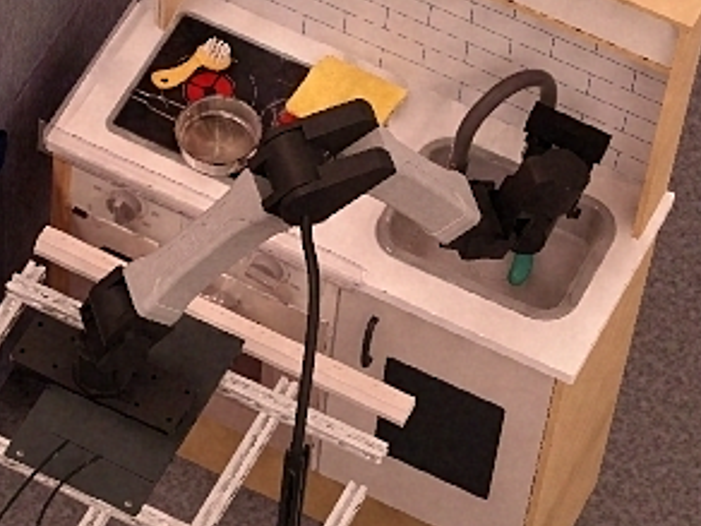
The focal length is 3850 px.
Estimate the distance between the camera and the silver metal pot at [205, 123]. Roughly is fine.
approx. 438 cm
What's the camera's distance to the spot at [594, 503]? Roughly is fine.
approx. 489 cm
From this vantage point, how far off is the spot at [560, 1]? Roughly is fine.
approx. 410 cm
